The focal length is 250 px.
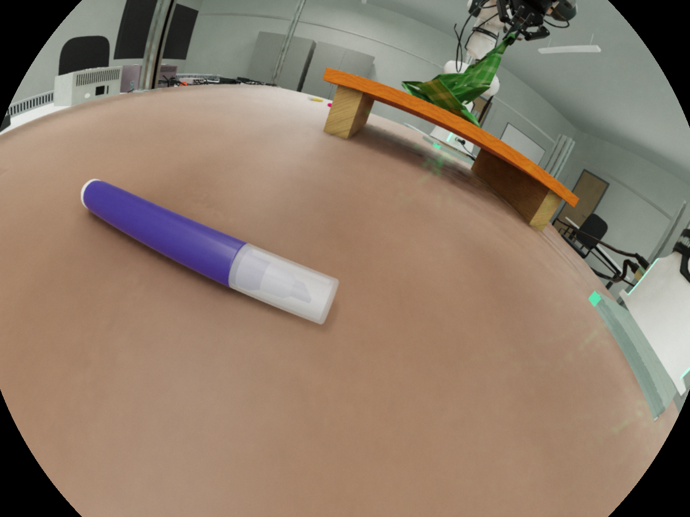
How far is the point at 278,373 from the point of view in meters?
0.065

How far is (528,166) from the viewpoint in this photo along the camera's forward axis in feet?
1.031

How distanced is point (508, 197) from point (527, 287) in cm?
40.8

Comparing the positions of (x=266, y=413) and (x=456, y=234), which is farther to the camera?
(x=456, y=234)

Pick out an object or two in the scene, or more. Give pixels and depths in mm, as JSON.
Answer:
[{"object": "raised wooden platform", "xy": [496, 160], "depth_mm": 562}, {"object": "purple pen", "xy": [136, 221], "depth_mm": 72}]

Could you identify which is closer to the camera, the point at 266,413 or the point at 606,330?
the point at 266,413

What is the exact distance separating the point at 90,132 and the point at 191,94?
389mm

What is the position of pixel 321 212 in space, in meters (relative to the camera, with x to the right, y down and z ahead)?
(-0.014, -0.027, 0.147)

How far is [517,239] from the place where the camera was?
0.889 ft

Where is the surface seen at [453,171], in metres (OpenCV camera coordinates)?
(0.238, -0.191, 0.501)

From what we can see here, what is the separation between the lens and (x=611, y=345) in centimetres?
15.1

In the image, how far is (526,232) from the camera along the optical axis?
13.03 inches

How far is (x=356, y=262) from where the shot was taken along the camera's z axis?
0.392 feet

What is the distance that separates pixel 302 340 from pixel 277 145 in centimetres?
21.6

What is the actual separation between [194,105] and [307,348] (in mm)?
450

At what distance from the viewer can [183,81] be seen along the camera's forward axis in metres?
0.718

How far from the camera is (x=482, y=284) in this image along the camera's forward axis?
145 millimetres

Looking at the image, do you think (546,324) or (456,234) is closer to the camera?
(546,324)
